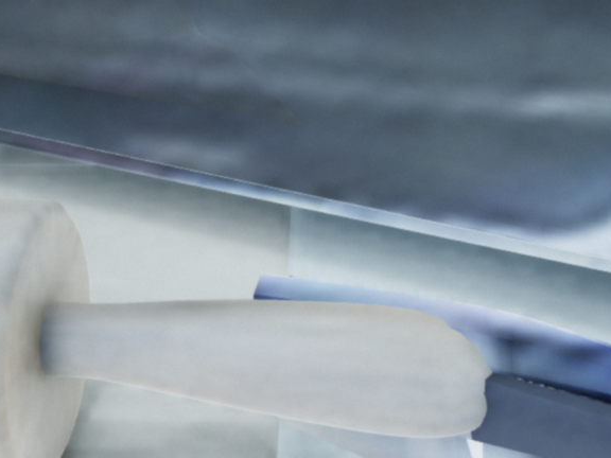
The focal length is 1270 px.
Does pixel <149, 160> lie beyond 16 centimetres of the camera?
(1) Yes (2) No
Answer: (1) Yes
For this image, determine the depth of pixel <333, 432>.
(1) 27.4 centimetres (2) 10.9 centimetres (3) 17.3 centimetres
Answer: (1) 27.4 centimetres
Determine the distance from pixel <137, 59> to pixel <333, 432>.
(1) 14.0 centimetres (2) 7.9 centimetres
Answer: (1) 14.0 centimetres
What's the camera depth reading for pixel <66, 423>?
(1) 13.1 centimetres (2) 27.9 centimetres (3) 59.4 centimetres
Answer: (2) 27.9 centimetres
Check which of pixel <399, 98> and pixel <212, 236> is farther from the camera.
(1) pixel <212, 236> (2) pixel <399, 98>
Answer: (1) pixel <212, 236>
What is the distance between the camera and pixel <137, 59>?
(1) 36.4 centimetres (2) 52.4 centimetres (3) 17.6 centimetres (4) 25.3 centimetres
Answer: (1) 36.4 centimetres
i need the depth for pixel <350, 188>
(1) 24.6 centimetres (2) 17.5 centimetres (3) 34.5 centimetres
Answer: (3) 34.5 centimetres
